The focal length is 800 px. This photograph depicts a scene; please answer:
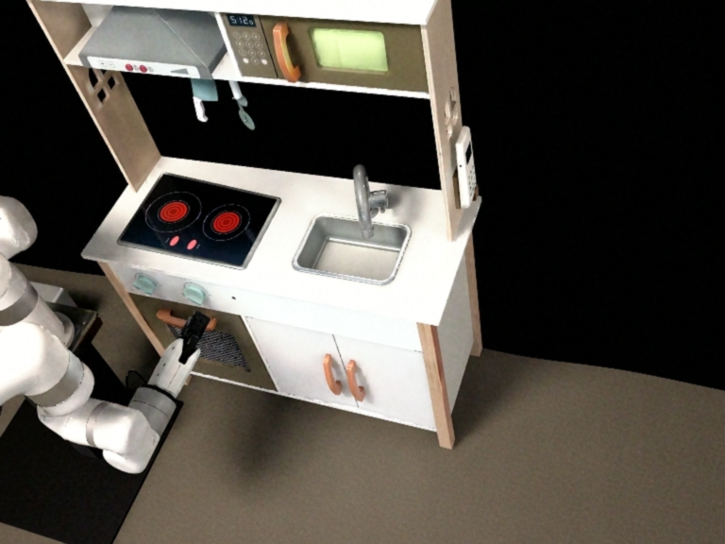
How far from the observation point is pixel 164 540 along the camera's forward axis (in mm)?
1656

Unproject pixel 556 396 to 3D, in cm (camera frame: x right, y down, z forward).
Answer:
(41.7, 26.7, 171.4)

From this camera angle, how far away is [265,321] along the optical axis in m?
1.51

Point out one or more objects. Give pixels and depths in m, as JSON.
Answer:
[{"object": "grey sink basin", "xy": [336, 244], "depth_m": 1.499}, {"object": "faucet spout", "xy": [362, 201], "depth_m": 1.305}, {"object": "white cabinet door", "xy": [366, 366], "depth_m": 1.527}, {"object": "pizza cutter", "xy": [244, 116], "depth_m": 1.411}, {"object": "cleaver", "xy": [205, 93], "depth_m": 1.402}, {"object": "white toy phone", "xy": [469, 185], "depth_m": 1.320}]

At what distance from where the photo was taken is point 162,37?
1.25m

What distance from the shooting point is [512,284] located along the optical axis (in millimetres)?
1912

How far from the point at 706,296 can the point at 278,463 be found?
1.03 metres

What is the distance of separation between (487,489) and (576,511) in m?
0.18

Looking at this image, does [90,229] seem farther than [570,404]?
Yes

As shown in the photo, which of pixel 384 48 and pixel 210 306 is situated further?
pixel 210 306

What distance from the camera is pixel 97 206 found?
232.0 cm

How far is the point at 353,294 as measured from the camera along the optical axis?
1353mm

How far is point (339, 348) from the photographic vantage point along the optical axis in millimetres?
1511

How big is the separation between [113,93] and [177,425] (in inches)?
30.12

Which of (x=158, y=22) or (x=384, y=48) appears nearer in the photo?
(x=384, y=48)

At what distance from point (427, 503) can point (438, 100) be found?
2.787 feet

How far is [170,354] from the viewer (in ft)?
4.61

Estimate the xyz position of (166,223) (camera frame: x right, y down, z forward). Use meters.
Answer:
(-0.376, -0.093, 1.529)
